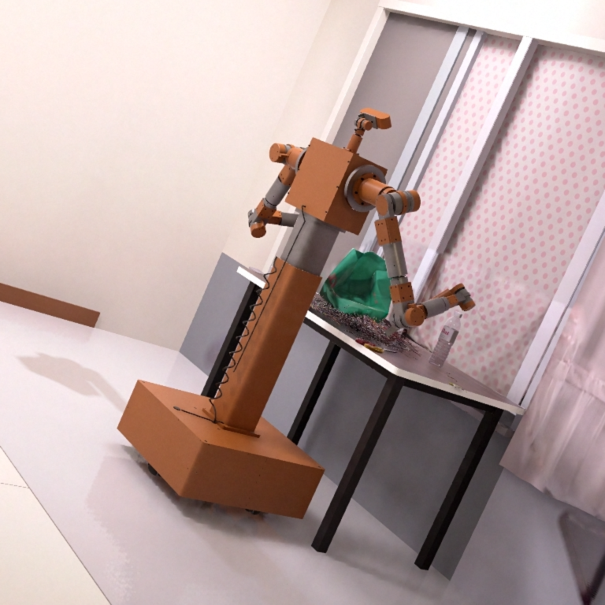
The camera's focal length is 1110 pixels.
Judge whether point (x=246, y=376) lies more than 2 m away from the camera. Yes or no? Yes
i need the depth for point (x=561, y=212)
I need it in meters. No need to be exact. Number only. 4.5
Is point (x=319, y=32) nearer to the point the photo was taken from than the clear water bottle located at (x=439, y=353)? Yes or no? No
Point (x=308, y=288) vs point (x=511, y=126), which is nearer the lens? point (x=308, y=288)
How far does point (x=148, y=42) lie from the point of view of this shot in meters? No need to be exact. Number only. 5.6
